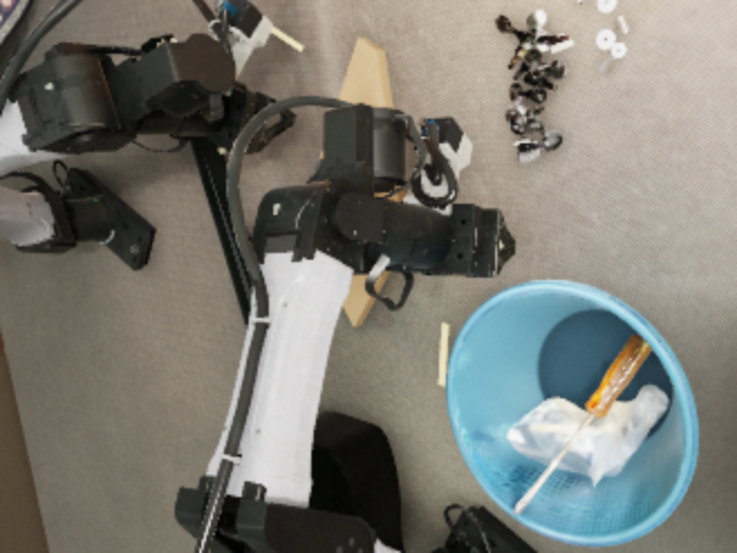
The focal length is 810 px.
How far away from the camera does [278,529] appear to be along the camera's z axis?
53.0 centimetres

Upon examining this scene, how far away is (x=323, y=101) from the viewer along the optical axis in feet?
2.431

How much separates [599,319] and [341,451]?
0.332 metres

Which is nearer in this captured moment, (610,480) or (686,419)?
(686,419)

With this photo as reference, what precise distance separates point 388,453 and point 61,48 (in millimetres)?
561

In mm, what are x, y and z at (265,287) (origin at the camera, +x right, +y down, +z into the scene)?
(-75, 8, 595)

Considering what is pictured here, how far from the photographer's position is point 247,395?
56.4 centimetres

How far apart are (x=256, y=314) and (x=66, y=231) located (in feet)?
2.111

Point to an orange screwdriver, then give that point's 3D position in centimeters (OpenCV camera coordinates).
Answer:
(601,395), at (21.6, 11.0, 74.1)

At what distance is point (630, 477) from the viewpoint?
0.737 m

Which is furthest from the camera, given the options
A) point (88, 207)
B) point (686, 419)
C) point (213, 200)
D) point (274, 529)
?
point (88, 207)

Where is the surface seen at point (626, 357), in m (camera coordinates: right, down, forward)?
(0.239, 0.075, 0.739)

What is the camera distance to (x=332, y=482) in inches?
36.26

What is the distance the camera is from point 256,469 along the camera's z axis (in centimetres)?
54.5

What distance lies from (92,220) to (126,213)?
0.047m

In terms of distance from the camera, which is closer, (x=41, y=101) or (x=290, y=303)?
(x=290, y=303)

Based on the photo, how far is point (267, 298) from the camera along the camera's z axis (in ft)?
1.941

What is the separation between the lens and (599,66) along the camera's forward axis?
74.3cm
